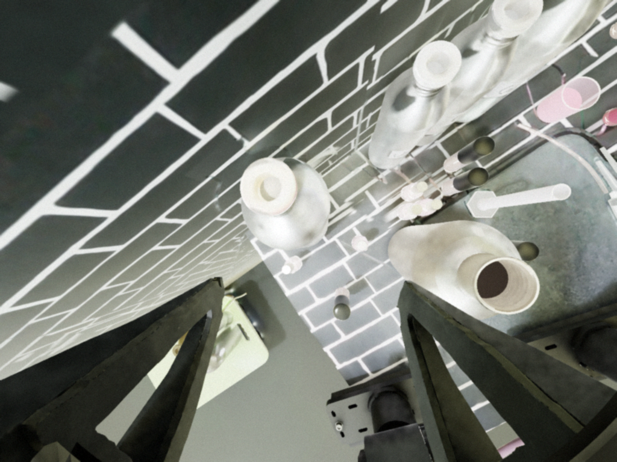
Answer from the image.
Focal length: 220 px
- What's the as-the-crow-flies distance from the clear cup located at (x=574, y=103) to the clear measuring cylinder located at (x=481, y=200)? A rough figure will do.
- around 18 centimeters
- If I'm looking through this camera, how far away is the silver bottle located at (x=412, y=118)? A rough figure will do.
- around 21 centimeters
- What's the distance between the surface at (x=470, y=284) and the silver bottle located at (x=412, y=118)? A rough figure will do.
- around 16 centimeters
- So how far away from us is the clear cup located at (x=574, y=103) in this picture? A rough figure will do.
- around 32 centimeters
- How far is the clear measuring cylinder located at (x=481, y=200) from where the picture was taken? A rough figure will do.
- around 35 centimeters
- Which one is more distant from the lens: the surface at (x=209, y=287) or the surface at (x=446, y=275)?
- the surface at (x=446, y=275)
